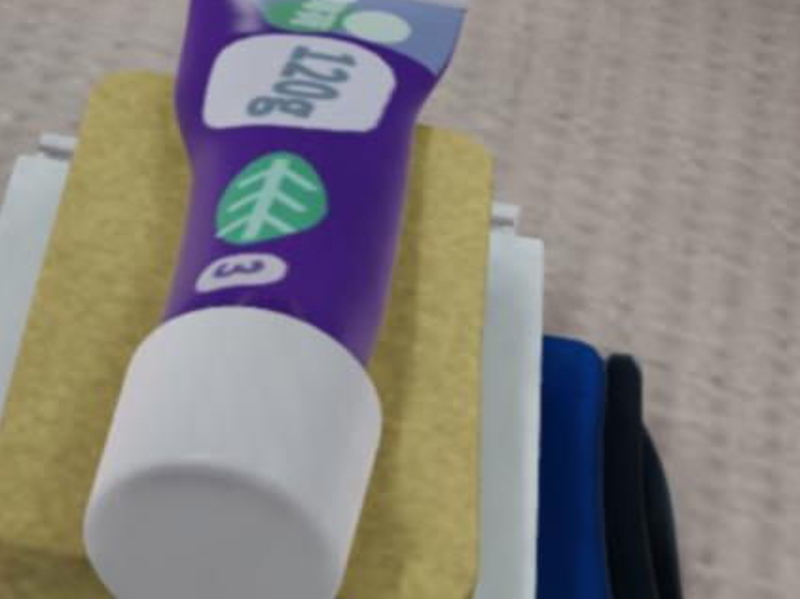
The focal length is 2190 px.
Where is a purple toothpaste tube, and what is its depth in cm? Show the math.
Location: (273, 192)
Edges: (184, 143), (408, 176)
Size in pixels = √((408 - 184)² + (176 - 143)²) = 226 px
True size ≈ 3.6 cm
Distance = focal length × true size / size in pixels = 2190 × 3.6 / 226 = 34.9 cm
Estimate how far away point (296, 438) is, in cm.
27.2
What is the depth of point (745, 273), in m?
0.472
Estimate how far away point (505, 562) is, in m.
0.334
